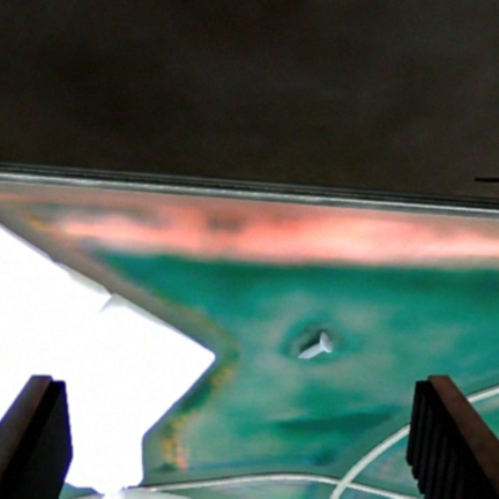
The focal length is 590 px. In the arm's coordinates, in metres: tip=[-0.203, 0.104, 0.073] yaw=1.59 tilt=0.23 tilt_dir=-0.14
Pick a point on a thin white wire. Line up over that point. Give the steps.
Thin white wire: at (221, 482)
Going straight down, the gripper lands at: (241, 284)
Offset right in the picture ≈ -0.006 m
Offset up in the picture ≈ -0.091 m
Picture right, in the arm's axes = (cos(yaw), sin(yaw)) = (cos(1.59), sin(1.59)) = (-0.019, 1.000)
Picture up, in the arm's axes = (-sin(yaw), cos(yaw)) = (-1.000, -0.019)
Move = offset right × picture right + offset up × picture up = -0.006 × (-0.019, 1.000) + (-0.091) × (-1.000, -0.019) = (0.091, -0.004) m
Goal = tip + move = (-0.203, 0.104) + (0.091, -0.004) = (-0.112, 0.100) m
Length of the move = √(0.091² + (-0.004)²) = 0.091 m
Lined up to begin with (within 0.02 m)? 0.091 ≥ 0.02, so no
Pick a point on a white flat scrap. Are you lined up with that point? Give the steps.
White flat scrap: at (123, 347)
Going straight down, the gripper lands at: (241, 284)
Offset right in the picture ≈ -0.034 m
Offset up in the picture ≈ -0.016 m
Picture right, in the arm's axes = (cos(yaw), sin(yaw)) = (cos(1.59), sin(1.59)) = (-0.019, 1.000)
Picture up, in the arm's axes = (-sin(yaw), cos(yaw)) = (-1.000, -0.019)
Move = offset right × picture right + offset up × picture up = -0.034 × (-0.019, 1.000) + (-0.016) × (-1.000, -0.019) = (0.017, -0.034) m
Goal = tip + move = (-0.203, 0.104) + (0.017, -0.034) = (-0.186, 0.070) m
Length of the move = √(0.017² + (-0.034)²) = 0.038 m
Lined up (within 0.02 m)? 0.038 ≥ 0.02, so no
